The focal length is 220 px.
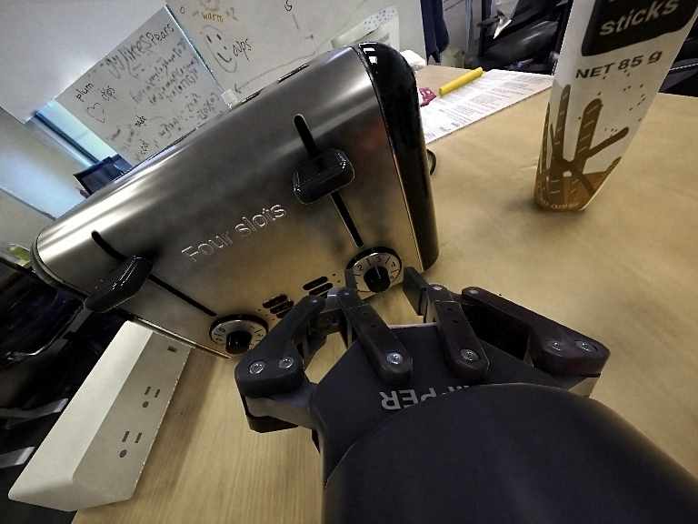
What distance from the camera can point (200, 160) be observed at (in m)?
0.12

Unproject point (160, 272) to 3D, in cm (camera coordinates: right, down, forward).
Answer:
(-13.1, 0.7, 15.0)

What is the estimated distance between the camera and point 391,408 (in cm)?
6.3

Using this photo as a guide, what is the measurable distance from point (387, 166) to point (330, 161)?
1.73 inches

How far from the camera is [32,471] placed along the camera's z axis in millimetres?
184

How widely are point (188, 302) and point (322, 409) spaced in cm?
16.1

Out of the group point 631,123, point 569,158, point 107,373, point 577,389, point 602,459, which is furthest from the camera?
point 107,373

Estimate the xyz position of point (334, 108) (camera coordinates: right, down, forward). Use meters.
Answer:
(-0.007, -0.081, 0.114)

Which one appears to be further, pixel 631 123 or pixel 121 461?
pixel 121 461

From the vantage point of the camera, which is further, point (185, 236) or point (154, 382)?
point (154, 382)

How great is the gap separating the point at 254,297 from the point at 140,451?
0.645 feet

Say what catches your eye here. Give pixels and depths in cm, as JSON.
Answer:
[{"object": "white power strip box", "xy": [142, 378], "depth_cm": 22.9}, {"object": "printed paper", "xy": [465, 102], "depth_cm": 45.1}, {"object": "tall snack carton", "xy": [617, 34], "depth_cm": 12.8}]

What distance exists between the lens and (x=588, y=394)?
0.266 feet

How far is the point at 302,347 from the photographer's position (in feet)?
0.33

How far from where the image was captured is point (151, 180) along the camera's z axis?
12.5 centimetres

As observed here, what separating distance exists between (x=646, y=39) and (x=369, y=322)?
0.751 ft

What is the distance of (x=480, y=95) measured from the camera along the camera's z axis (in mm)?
446

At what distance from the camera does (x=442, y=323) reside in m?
0.09
